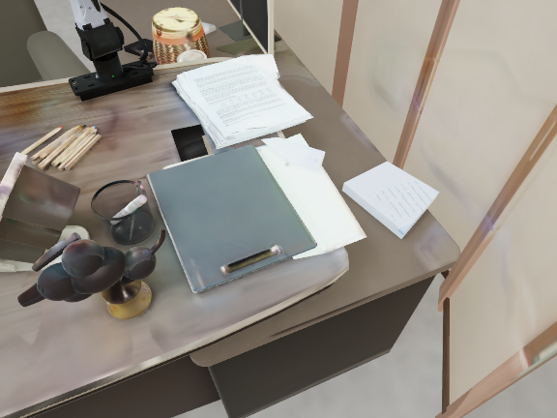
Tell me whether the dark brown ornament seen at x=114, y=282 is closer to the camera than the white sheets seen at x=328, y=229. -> Yes
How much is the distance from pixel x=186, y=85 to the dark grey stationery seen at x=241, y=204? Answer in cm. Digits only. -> 42
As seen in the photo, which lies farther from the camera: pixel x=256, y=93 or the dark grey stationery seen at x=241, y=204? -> pixel x=256, y=93
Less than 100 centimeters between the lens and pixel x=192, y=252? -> Yes
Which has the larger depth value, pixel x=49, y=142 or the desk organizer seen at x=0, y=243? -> pixel x=49, y=142
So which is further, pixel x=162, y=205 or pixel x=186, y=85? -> pixel x=186, y=85
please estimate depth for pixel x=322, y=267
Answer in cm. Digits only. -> 73
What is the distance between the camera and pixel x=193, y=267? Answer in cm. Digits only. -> 72
